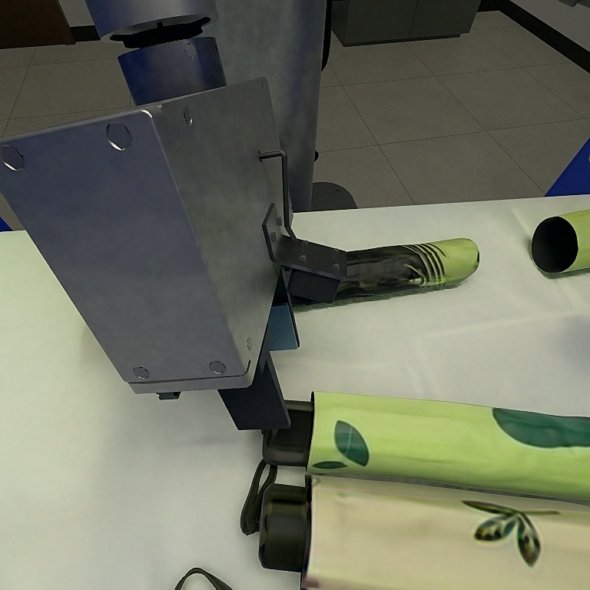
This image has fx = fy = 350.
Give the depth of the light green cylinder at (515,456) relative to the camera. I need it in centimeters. 21.5
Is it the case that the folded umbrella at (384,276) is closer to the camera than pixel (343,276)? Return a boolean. false
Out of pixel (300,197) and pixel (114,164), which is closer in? pixel (114,164)
